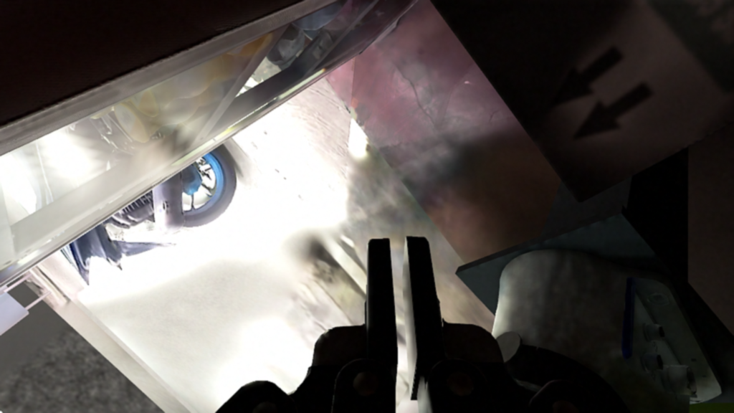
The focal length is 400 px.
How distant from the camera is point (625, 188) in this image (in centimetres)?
47.6

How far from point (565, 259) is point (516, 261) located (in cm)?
5.1

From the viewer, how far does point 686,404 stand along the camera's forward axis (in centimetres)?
36.8

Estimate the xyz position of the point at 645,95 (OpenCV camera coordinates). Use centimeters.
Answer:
(15.5, -6.2, 22.6)

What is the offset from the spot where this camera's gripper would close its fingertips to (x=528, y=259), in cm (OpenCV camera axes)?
(15.2, 3.7, 28.3)

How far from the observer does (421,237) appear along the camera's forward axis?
11.2 centimetres

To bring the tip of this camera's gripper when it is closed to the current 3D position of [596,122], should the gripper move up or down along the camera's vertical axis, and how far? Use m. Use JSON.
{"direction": "up", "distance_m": 0.068}

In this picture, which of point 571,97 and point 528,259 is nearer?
point 571,97

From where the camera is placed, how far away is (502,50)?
0.908 ft

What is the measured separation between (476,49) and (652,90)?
115 mm

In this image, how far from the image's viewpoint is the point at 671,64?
0.213 meters

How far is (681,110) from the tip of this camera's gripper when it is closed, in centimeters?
19.8

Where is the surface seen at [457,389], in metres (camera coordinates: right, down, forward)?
(0.017, 0.034, 0.076)

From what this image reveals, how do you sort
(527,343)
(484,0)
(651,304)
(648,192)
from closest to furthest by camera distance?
(484,0)
(527,343)
(651,304)
(648,192)

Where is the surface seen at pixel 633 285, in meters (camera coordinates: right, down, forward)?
(0.231, 0.069, 0.351)

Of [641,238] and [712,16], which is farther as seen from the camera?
[641,238]

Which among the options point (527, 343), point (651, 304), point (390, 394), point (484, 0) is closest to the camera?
point (390, 394)

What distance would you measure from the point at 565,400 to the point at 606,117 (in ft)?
0.718

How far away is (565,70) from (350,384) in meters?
0.246

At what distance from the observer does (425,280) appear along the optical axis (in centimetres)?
10.0

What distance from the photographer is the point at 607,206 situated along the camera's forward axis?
47.4 cm

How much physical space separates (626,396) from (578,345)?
0.053 m

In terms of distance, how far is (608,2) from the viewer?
0.224 m

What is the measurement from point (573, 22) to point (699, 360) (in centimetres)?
33.5

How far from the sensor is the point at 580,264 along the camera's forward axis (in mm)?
370

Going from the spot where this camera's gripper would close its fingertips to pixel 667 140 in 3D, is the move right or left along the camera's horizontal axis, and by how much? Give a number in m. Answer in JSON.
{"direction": "right", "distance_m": 0.158}

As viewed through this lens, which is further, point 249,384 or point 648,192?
point 648,192
